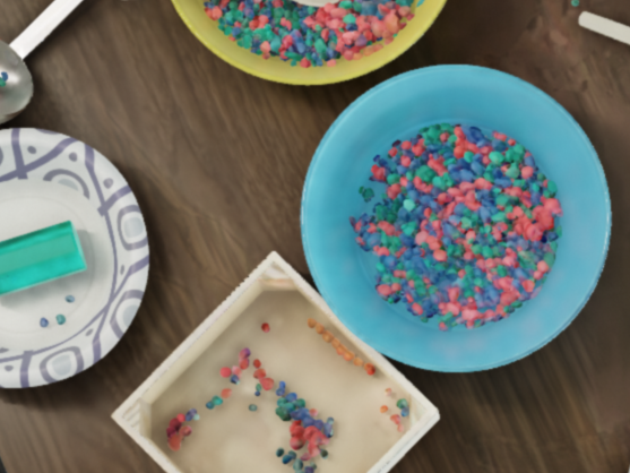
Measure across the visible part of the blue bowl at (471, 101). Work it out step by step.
Physical size ≈ 17.5 cm
Edges: (300, 218), (610, 218)
Apparent size = 610 − 300 = 310 px
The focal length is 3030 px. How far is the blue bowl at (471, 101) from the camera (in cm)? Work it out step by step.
Distance = focal length × physical size ÷ apparent size = 3030 × 17.5 ÷ 310 = 171.0 cm
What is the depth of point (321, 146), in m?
1.715
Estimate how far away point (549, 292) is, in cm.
174.5
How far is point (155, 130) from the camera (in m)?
1.788
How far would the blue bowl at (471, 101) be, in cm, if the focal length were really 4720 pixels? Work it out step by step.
Distance = focal length × physical size ÷ apparent size = 4720 × 17.5 ÷ 310 = 266.5 cm
